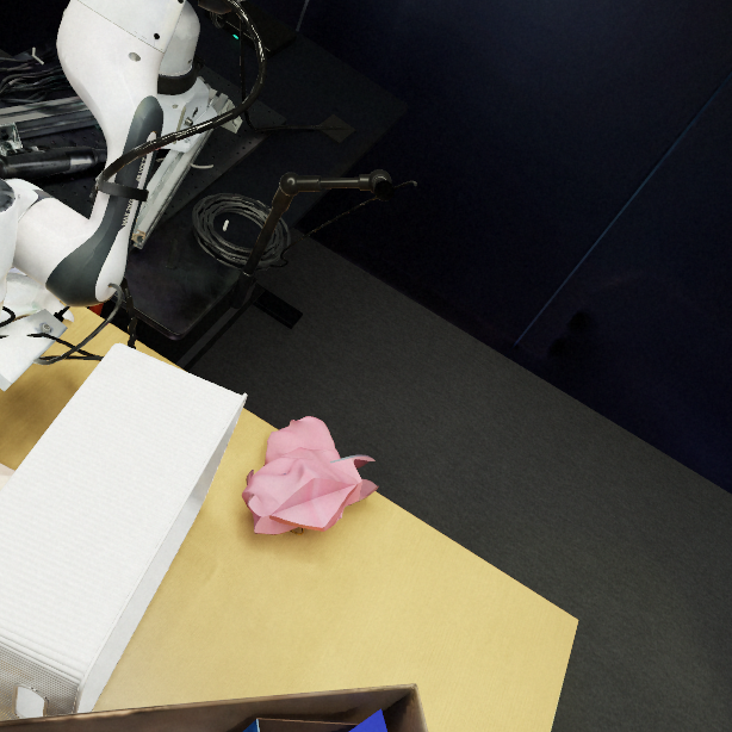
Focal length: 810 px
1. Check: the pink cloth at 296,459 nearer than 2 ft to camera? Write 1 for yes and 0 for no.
0
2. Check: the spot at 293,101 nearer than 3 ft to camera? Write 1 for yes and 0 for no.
0
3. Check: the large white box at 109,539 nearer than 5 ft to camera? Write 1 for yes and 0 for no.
1
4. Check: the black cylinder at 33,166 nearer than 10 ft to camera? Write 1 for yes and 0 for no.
1
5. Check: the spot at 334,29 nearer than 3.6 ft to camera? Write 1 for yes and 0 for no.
0
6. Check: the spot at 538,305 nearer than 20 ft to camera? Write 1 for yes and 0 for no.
1
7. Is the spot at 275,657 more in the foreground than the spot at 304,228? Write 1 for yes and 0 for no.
1
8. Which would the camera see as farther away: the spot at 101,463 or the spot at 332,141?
the spot at 332,141
